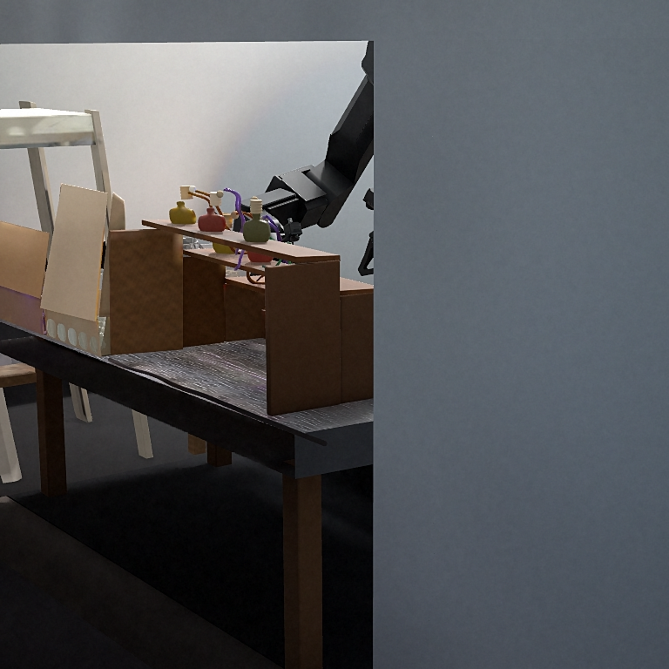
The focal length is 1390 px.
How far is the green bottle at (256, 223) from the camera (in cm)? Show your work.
True size ~ 6.7 cm
Edges: (256, 196), (256, 241)
Apparent size = 241 - 196 = 45 px
Distance from the camera = focal length * true size / apparent size = 1390 * 6.7 / 45 = 207.0 cm
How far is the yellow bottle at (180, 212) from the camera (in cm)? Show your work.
True size ~ 4.2 cm
Edges: (168, 212), (194, 212)
Apparent size = 194 - 168 = 26 px
Distance from the camera = focal length * true size / apparent size = 1390 * 4.2 / 26 = 224.5 cm
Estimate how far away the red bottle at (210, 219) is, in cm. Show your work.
True size ~ 4.3 cm
Edges: (197, 219), (225, 219)
Apparent size = 225 - 197 = 28 px
Distance from the camera = focal length * true size / apparent size = 1390 * 4.3 / 28 = 213.5 cm
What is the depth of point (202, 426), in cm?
207.0
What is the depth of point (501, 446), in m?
1.478
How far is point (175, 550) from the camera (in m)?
2.453
